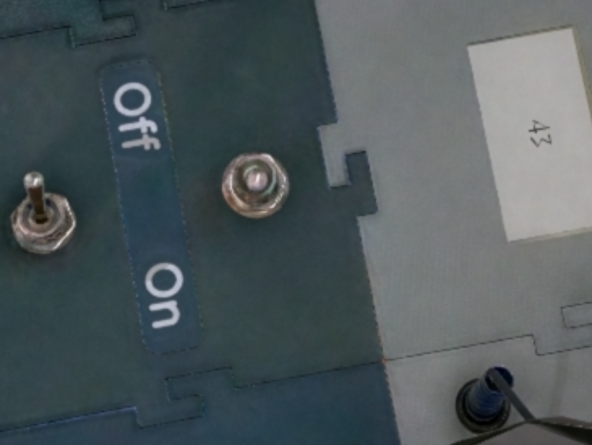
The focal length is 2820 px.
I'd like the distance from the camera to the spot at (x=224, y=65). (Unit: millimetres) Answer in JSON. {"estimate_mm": 714}
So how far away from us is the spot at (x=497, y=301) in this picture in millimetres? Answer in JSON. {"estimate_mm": 700}
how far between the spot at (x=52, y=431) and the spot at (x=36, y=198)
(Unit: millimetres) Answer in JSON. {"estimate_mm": 57}
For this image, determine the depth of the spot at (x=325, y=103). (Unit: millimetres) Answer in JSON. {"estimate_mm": 712}
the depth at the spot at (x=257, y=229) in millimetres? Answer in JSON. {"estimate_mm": 705}
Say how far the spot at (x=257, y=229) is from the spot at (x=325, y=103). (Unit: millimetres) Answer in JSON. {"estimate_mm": 37}
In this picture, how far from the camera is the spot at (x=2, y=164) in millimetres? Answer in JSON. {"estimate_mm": 709}
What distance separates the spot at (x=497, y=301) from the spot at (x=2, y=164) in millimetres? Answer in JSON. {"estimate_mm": 129}
